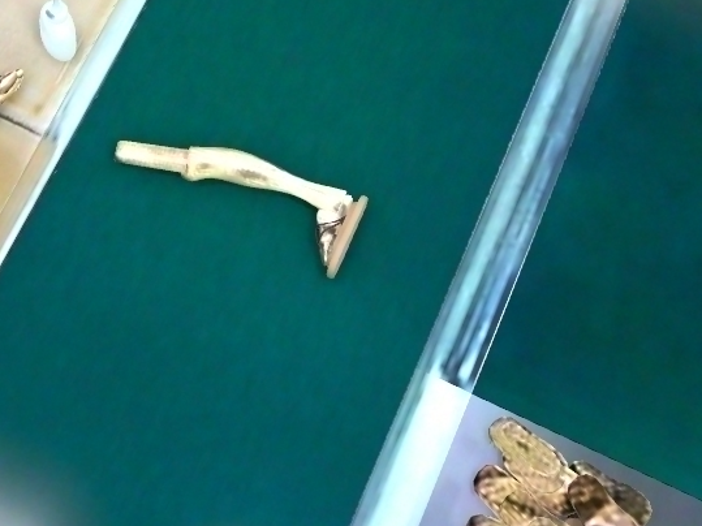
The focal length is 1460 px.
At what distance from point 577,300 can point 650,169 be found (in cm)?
16.3

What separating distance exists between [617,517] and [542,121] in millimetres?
401

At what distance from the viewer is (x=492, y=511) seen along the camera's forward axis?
134.7 cm

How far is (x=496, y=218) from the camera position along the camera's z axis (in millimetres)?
1445

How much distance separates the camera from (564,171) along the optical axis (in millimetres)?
1478

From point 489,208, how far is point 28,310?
0.46 meters

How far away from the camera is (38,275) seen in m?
1.35

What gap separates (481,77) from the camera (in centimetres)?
149.1

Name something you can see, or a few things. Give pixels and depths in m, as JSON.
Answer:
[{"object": "white bottle", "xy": [63, 41], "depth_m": 1.375}]

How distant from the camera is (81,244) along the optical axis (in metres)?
1.37

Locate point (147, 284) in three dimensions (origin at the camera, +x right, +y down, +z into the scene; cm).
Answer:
(-19.1, 2.0, 137.0)

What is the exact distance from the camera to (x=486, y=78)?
1492mm

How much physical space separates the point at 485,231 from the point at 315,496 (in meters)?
0.31

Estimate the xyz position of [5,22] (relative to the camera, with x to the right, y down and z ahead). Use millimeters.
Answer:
(-341, -238, 1421)

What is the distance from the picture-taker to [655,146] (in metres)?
1.50
